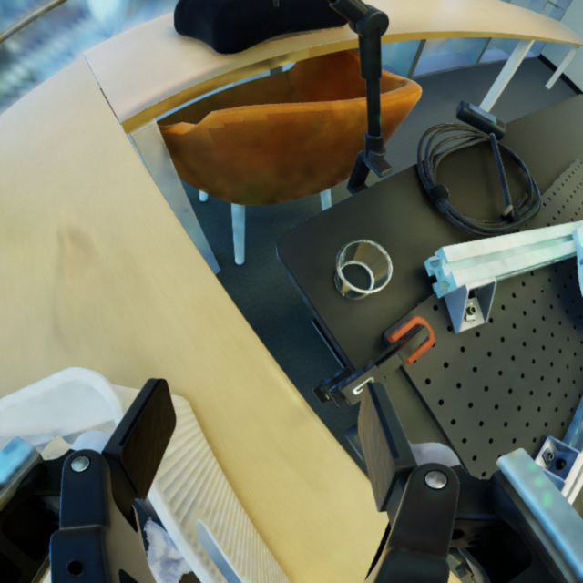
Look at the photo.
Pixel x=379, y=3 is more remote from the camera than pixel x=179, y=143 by 12 cm.
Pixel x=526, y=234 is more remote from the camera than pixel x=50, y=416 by 11 cm.
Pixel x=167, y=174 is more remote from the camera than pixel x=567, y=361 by 28 cm.
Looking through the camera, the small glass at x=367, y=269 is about 28 cm away.
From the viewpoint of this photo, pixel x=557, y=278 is 29 cm away.
